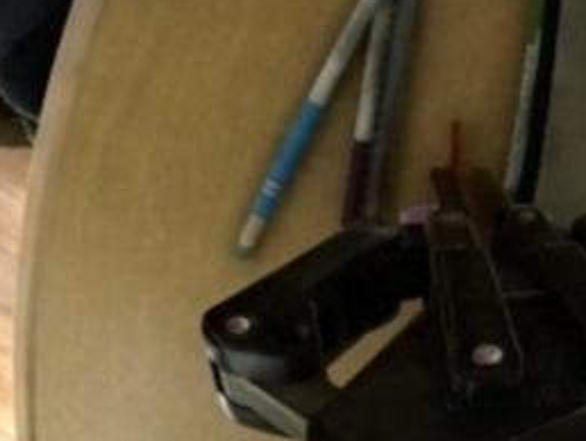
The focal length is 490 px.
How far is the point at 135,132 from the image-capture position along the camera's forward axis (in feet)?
0.663

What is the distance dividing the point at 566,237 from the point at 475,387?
0.069 m

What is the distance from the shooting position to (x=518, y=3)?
167mm

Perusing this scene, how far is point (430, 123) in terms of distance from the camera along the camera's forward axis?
18.2cm

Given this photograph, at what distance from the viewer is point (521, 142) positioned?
17.0 centimetres

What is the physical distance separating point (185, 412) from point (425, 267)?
0.154 metres

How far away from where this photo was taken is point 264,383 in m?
0.089

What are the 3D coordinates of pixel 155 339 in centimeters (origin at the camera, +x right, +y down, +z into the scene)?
(-6.4, 5.5, 21.6)

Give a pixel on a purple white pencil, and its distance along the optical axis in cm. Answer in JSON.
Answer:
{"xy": [350, 198], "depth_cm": 18.4}

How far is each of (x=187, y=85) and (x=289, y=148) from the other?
0.175 ft

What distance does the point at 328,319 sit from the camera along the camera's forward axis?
4.41 inches

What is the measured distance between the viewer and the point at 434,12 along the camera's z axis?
17.4 centimetres

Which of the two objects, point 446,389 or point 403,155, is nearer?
point 446,389

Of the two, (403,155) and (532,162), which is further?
(403,155)

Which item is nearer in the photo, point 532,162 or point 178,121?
point 532,162

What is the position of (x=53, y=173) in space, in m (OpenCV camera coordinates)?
(-0.114, -0.017, 0.213)

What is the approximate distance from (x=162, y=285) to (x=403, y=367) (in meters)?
0.150

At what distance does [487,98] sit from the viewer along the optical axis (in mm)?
176
